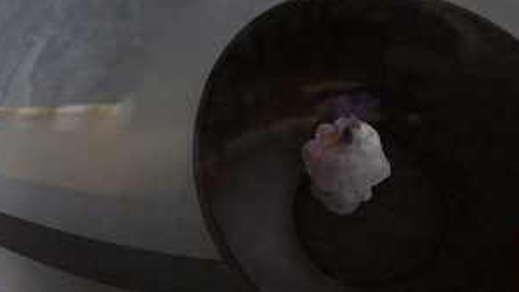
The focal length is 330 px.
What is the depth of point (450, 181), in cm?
39.0
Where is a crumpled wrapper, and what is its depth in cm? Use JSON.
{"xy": [339, 181], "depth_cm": 30.5}
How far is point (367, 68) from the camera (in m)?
0.35
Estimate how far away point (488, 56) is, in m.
0.28
